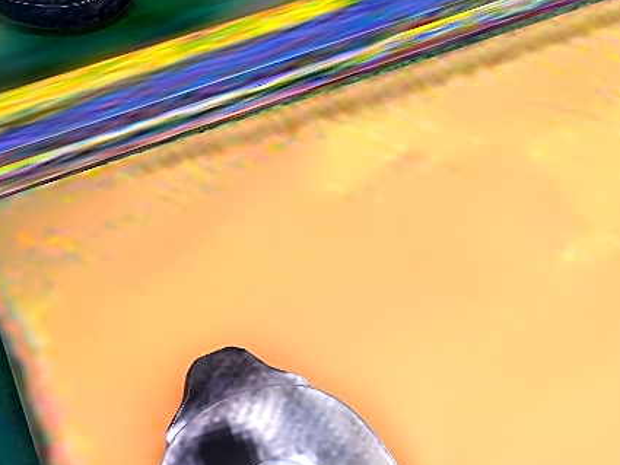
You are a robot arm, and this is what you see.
Quick one: the surface at column 40, row 322 or the surface at column 110, row 75, which is farther out from the camera?
Options: the surface at column 110, row 75 | the surface at column 40, row 322
the surface at column 110, row 75
distance from camera to the surface at column 40, row 217?
Options: 10.8 in | 17.2 in
10.8 in
Check whether the distance from the camera to the surface at column 276, row 220 exceeds 30 in.
Options: Yes | No
No
What is the true 3D distance from the surface at column 533, row 172 to the surface at column 156, row 177?
Options: 3.8 in | 8.0 in | 2.6 in | 5.5 in
5.5 in
What's the length of the vector from the surface at column 40, row 217 to the surface at column 310, row 145?
Options: 2.3 in | 4.1 in | 0.7 in | 1.3 in
4.1 in
